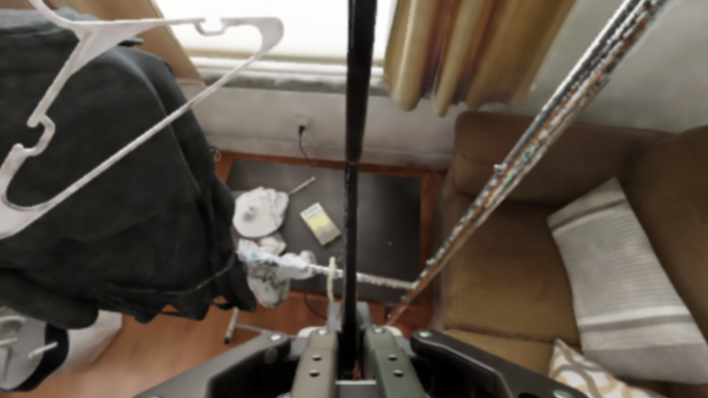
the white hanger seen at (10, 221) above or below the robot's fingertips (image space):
Above.
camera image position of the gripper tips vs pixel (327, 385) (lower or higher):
Higher.
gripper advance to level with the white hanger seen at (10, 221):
6 in.
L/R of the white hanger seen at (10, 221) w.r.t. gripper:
Left.
